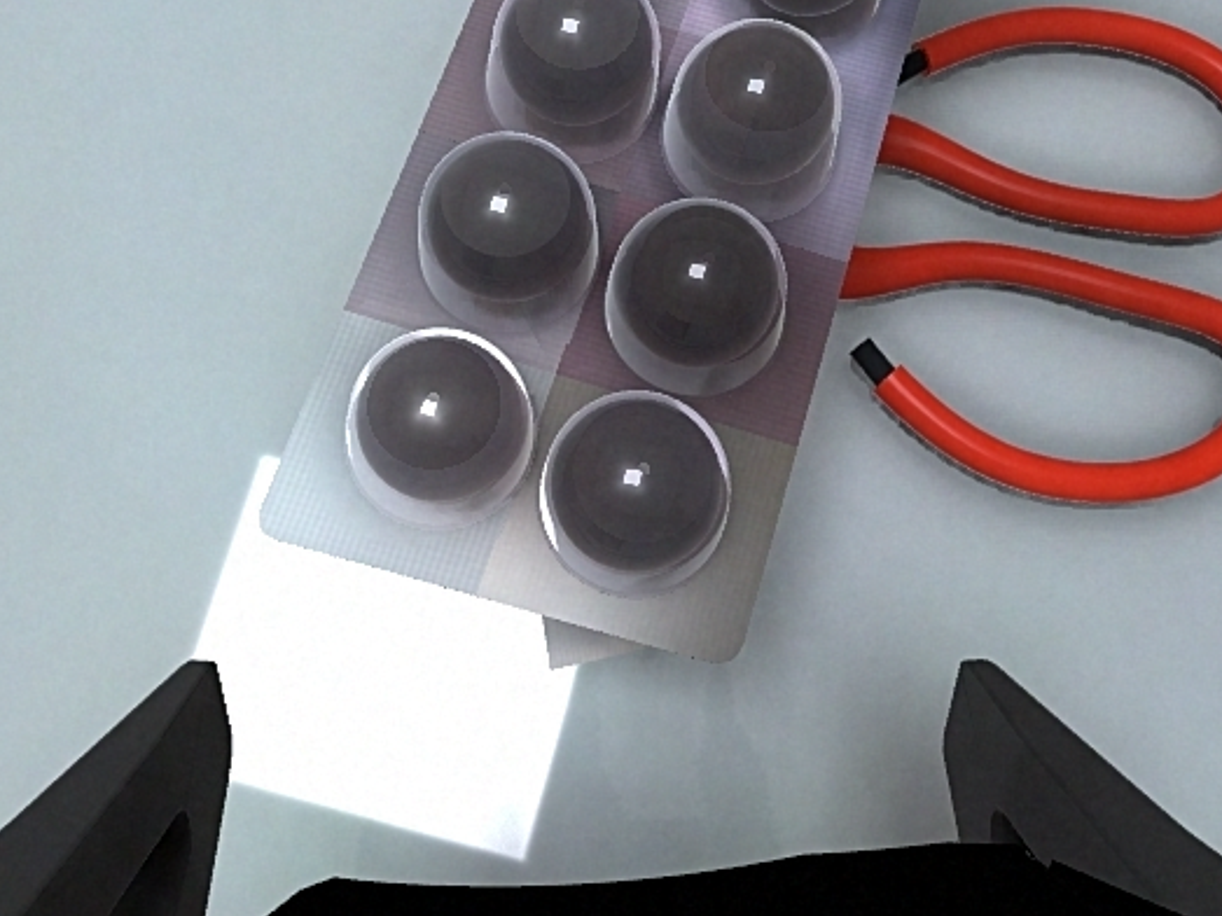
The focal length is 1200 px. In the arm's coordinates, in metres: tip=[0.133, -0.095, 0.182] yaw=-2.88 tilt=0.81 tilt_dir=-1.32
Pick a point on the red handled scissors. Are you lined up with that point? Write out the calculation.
Red handled scissors: pixel (1202, 466)
Going straight down, the gripper lands at: (576, 682)
Offset right in the picture ≈ 0.120 m
Offset up in the picture ≈ 0.040 m
Picture right, in the arm's axes = (cos(yaw), sin(yaw)) = (cos(-2.88), sin(-2.88)) = (-0.966, -0.259)
Picture up, in the arm's axes = (-sin(yaw), cos(yaw)) = (0.259, -0.966)
Move = offset right × picture right + offset up × picture up = 0.120 × (-0.966, -0.259) + 0.040 × (0.259, -0.966) = (-0.106, -0.070) m
New position = tip + move = (0.133, -0.095) + (-0.106, -0.070) = (0.027, -0.165) m
Distance to move = √((-0.106)² + (-0.070)²) = 0.127 m
Lined up (within 0.02 m)? 0.127 ≥ 0.02, so no
